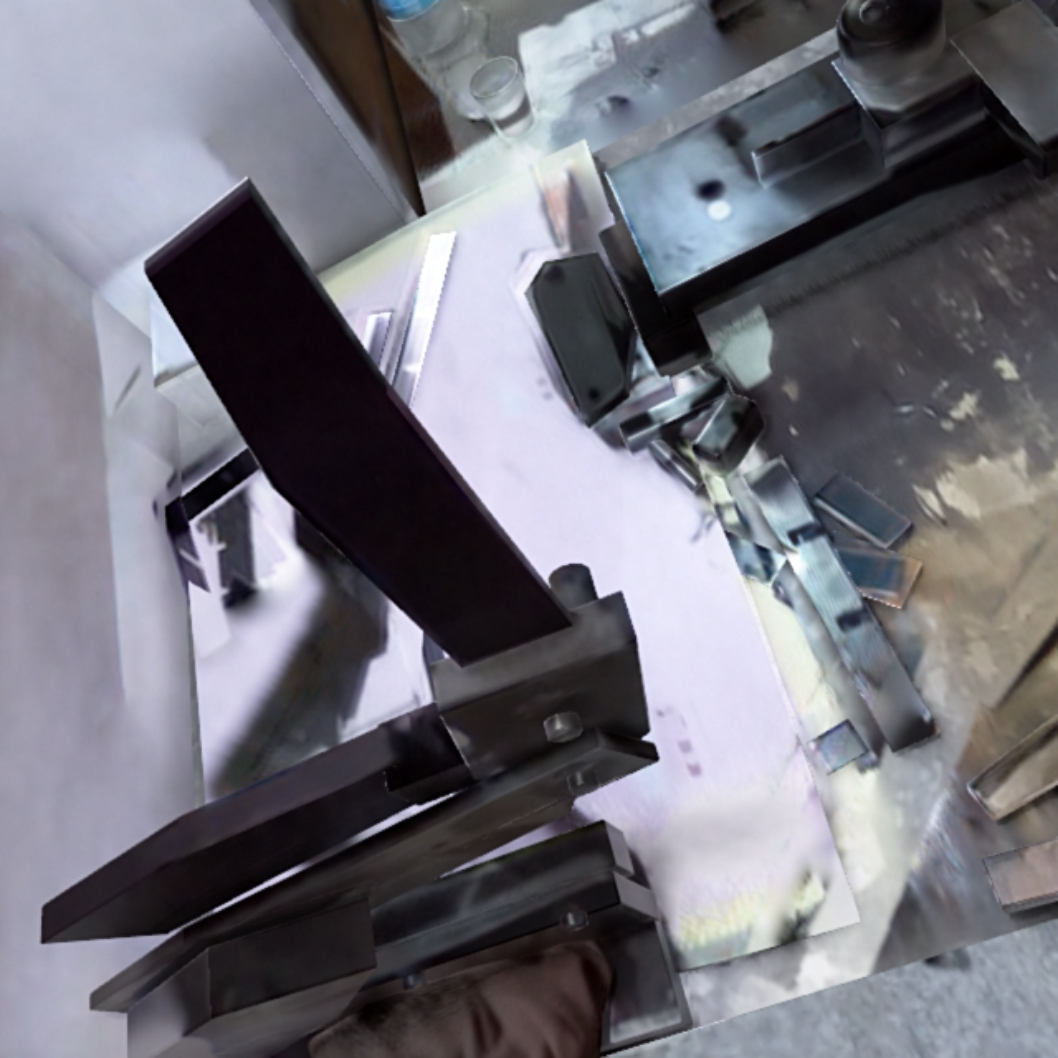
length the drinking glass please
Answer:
6.9 centimeters.
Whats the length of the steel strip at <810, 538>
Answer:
18.4 centimeters.
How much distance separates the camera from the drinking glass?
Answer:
92.4 centimeters.
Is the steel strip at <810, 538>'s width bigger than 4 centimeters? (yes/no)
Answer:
No.
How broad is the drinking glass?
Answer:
4.4 centimeters.
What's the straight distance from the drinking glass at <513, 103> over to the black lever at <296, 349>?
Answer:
79.4 centimeters.
